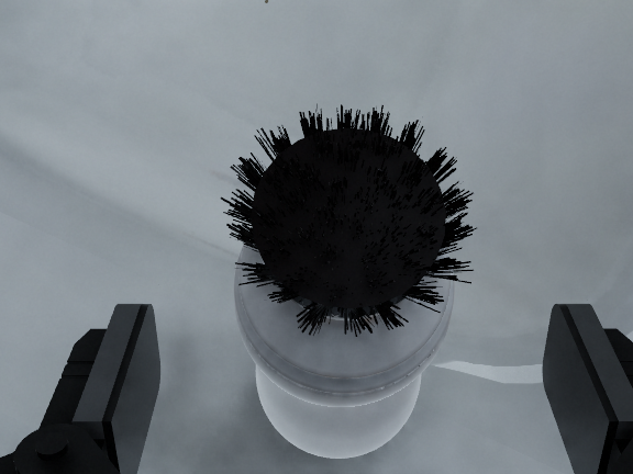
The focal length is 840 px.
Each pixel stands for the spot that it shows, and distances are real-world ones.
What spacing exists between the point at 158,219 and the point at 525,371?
0.420 ft

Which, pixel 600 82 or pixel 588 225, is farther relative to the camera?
pixel 600 82

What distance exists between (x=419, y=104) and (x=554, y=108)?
7.0 centimetres

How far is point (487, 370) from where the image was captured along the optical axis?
0.253 m

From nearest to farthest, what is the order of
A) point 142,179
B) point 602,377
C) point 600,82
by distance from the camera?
point 602,377, point 142,179, point 600,82

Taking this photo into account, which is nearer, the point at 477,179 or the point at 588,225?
the point at 588,225

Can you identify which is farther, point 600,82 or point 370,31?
point 370,31

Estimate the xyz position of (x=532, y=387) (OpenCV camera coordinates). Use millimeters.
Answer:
(65, 45, 251)

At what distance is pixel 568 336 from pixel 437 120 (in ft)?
0.783

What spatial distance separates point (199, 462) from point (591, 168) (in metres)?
0.179

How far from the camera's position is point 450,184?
0.355m

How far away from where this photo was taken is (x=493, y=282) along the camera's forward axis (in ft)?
0.968

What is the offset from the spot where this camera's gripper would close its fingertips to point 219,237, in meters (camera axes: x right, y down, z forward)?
(-0.041, -0.019, 0.104)

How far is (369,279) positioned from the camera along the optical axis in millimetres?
116

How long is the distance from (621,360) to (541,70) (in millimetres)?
239

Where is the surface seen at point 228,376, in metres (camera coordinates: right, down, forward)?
(-0.027, 0.042, 0.253)

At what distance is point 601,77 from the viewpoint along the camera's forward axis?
343 mm

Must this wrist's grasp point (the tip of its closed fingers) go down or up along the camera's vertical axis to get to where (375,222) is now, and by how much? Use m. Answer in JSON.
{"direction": "up", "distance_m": 0.021}

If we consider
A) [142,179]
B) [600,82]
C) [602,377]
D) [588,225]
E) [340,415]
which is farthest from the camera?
[600,82]

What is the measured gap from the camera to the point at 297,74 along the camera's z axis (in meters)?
0.417

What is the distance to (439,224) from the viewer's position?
0.119 m

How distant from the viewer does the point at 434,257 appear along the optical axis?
11.8cm

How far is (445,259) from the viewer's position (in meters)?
0.118

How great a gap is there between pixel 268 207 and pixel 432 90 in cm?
29.9

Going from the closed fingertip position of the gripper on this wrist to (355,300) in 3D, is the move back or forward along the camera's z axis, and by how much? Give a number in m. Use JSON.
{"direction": "back", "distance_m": 0.067}

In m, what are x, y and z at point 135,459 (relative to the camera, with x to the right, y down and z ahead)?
(-0.034, 0.042, 0.158)

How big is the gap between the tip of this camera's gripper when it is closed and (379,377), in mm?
40
